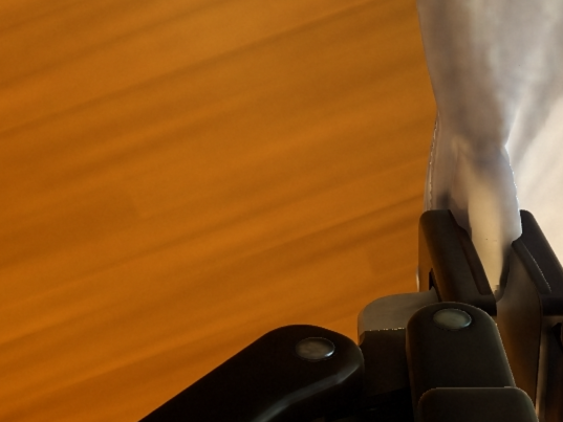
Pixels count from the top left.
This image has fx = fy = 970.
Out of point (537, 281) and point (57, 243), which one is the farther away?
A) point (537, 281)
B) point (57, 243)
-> B
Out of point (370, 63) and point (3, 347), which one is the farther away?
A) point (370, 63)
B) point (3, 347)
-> B
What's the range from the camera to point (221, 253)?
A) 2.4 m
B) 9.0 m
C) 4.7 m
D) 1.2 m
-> D
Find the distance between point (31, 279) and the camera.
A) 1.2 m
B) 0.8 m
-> A
